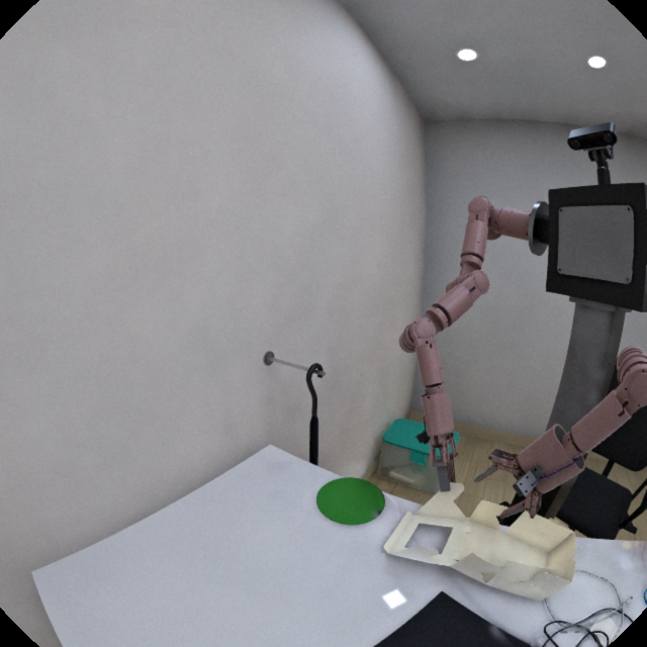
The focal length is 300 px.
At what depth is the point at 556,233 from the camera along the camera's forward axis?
57.5 cm

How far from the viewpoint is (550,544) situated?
1.127ft

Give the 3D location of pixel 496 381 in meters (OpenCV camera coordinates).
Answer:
(1.367, 0.458, 2.034)

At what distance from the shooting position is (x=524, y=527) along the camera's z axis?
0.382 meters

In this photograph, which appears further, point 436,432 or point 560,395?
point 560,395

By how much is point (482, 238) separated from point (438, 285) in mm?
1500

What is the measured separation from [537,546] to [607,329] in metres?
0.504

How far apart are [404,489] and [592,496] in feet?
3.776

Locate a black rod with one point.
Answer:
(313,437)

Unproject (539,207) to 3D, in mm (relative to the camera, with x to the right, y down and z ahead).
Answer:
(606, -325, 635)

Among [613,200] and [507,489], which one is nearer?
[613,200]

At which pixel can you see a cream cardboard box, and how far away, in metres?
(437, 540), 0.433 metres

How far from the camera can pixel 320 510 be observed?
55.5 centimetres

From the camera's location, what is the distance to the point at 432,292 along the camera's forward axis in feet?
7.322

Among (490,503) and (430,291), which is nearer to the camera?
(490,503)

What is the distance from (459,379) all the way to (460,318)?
49.8cm

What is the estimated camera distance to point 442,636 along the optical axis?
24.2 cm

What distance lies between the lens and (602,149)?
417 millimetres

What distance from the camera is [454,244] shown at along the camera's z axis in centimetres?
206.3
